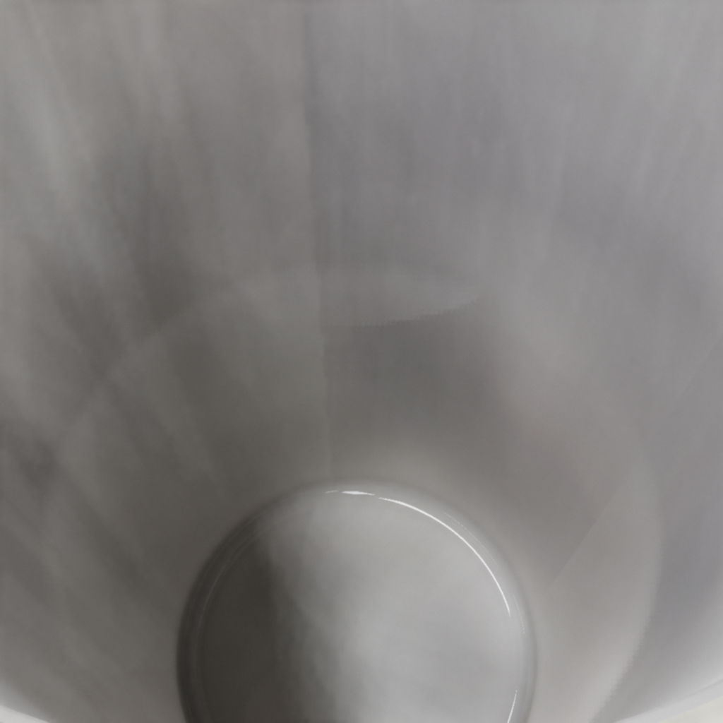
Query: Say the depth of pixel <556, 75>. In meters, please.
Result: 0.090 m
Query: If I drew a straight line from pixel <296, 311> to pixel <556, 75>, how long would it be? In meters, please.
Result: 0.054 m
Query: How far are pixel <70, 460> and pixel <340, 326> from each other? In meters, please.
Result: 0.045 m
